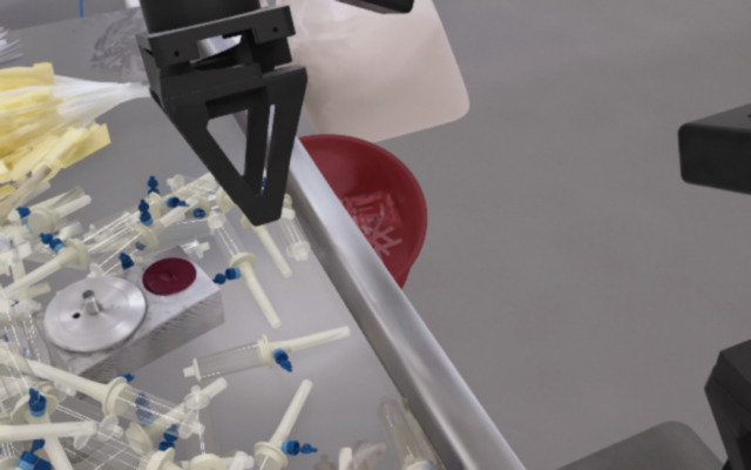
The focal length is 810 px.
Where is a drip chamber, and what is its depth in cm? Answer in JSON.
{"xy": [33, 223], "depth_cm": 49.6}
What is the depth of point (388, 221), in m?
1.835
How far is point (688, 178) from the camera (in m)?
0.295
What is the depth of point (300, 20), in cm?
178.5
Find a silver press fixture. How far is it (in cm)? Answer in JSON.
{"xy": [93, 309], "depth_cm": 44.8}
